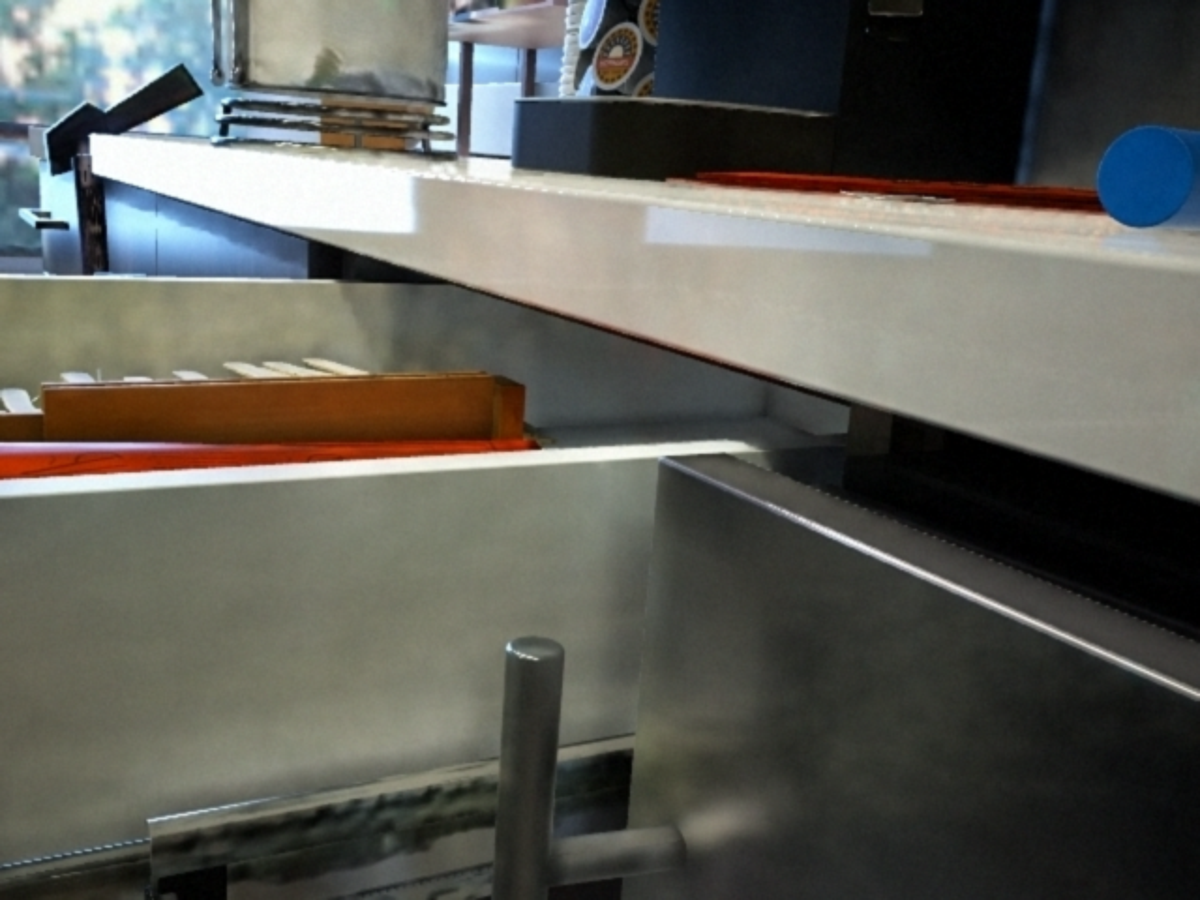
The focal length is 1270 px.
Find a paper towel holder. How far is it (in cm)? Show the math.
Pixel: (400, 117)
Edges: (215, 121), (455, 138)
Size in the image = √((455 - 215)² + (138 - 121)²) = 241 px
Actual size ≈ 15.4 cm
Distance from the camera = focal length · actual size / size in the image = 1270 · 15.4 / 241 = 81.2 cm
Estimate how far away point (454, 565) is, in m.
0.30
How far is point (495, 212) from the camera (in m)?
0.45
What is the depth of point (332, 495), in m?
0.28
